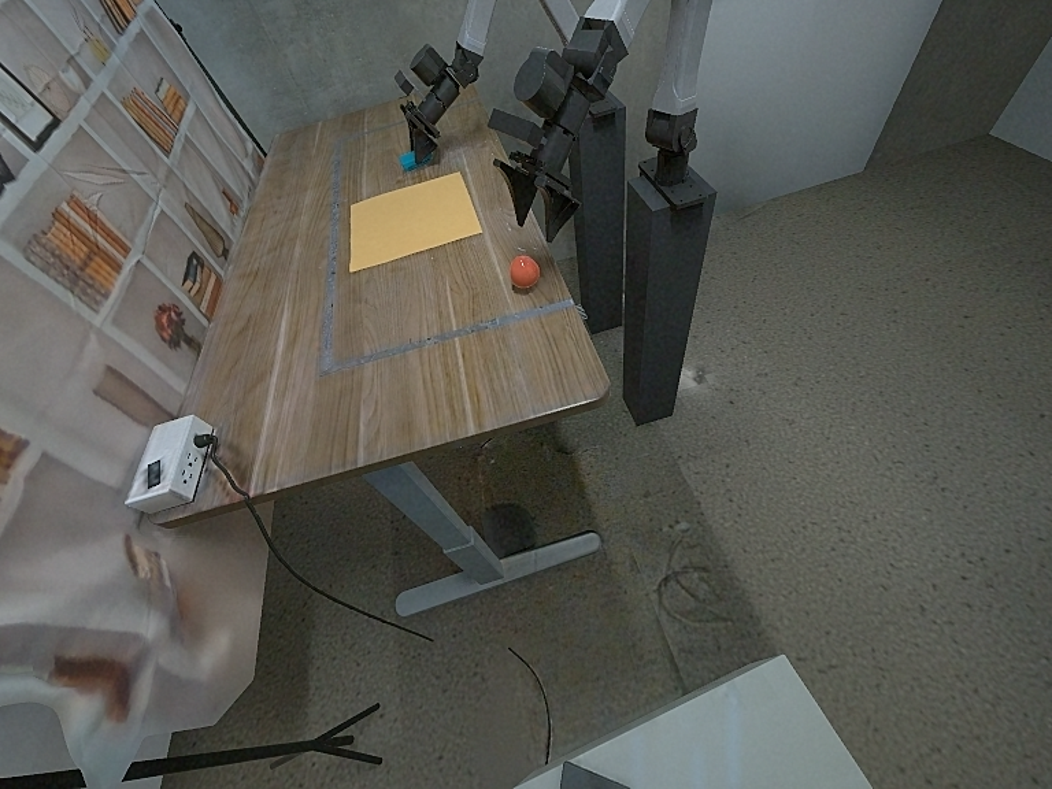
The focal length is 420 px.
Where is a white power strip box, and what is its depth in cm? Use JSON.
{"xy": [167, 476], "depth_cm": 62.5}
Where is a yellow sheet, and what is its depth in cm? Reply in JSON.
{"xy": [397, 237], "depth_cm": 98.2}
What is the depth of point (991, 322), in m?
1.576
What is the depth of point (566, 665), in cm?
118.0
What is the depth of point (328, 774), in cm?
112.8
